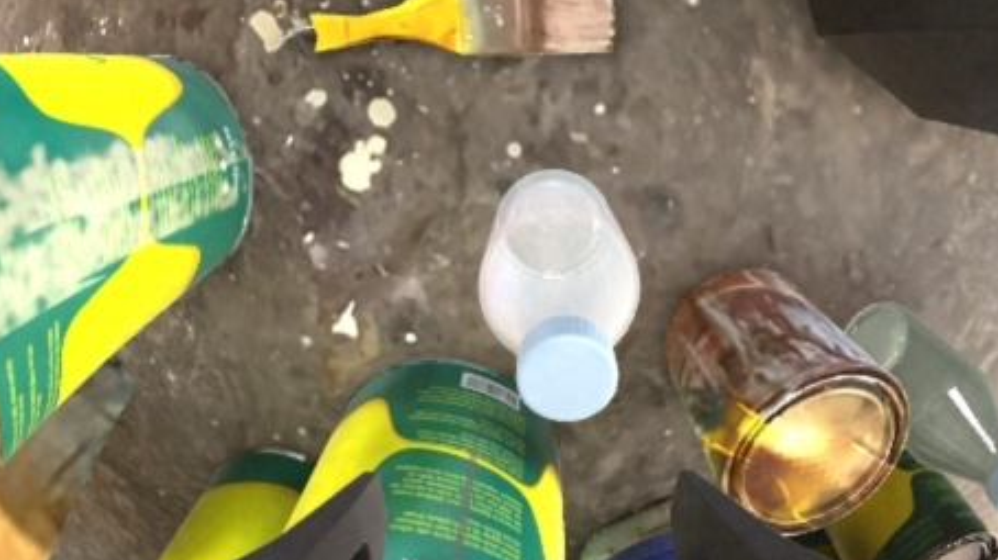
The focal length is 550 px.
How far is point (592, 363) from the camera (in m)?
0.159
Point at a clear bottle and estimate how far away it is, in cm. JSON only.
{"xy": [590, 262], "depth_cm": 19.6}
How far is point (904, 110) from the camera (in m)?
0.285
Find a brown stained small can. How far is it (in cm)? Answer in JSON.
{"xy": [724, 352], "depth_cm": 27.0}
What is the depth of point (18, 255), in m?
0.140
